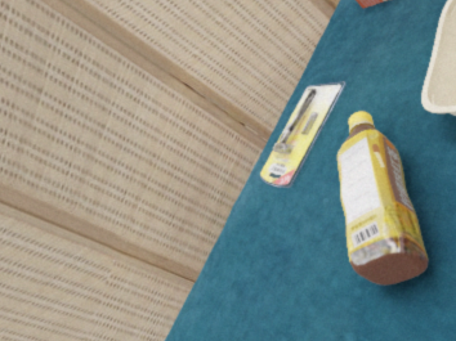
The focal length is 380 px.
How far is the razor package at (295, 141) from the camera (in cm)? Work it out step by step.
Real size ≈ 19.7 cm
Edges: (272, 185), (327, 83)
Apparent size = sqrt((327 - 272)^2 + (185 - 83)^2) = 116 px
Distance = focal length * real size / apparent size = 380 * 19.7 / 116 = 64.5 cm
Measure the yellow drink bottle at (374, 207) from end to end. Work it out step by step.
Real size ≈ 17.3 cm
Edges: (354, 128), (395, 284)
Apparent size = sqrt((395 - 354)^2 + (284 - 128)^2) = 161 px
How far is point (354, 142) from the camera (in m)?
0.429
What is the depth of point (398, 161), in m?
0.421
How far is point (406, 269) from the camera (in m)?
0.344
